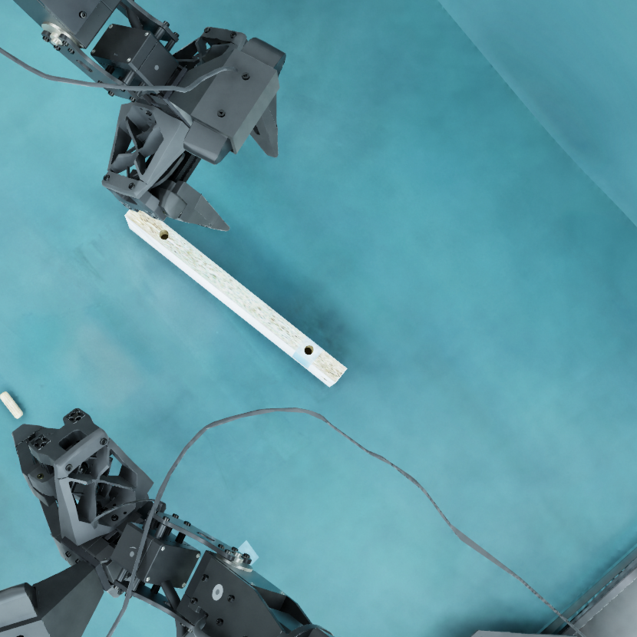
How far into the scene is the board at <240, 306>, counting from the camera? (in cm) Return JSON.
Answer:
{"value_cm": 96.6}
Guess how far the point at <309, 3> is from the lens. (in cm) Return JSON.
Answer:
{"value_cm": 105.9}
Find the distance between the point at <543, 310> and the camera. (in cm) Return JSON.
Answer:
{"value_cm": 104.2}
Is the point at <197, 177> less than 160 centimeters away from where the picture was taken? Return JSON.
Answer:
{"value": true}
